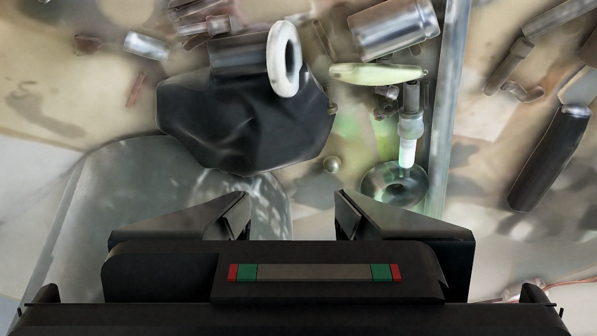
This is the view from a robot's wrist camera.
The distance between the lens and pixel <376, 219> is 14.0 centimeters.
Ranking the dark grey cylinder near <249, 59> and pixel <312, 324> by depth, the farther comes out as the dark grey cylinder near <249, 59>.
